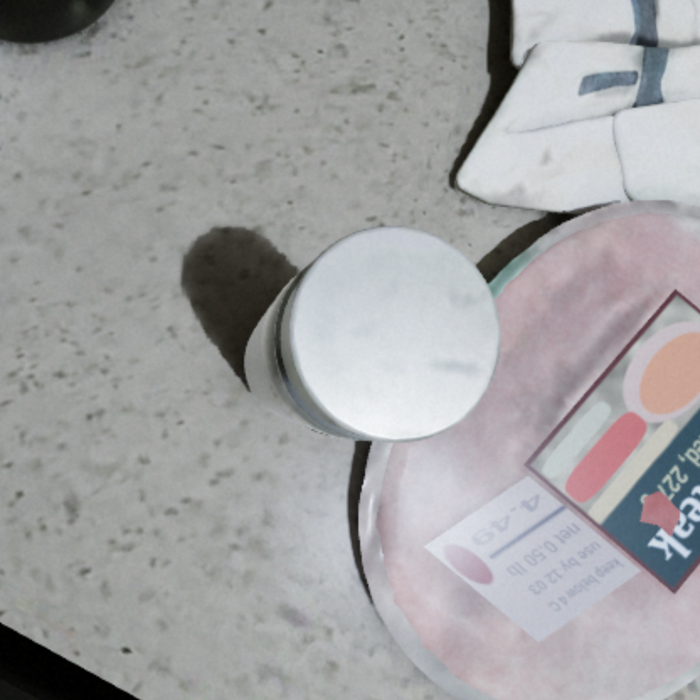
- is the camera less than 15 cm away from the pink meat package near [687, 480]
= no
- The white cloth towel near [556, 142] farther than the spot at pixel [384, 690] by? (in cm)
= 3.2
- Tell me how far into the scene the spot at pixel [542, 204] sits, measured from the camera. (in cm)
= 20.6
- How far off is the spot at pixel [503, 182] from whoever took this picture? (in cm)
= 20.2
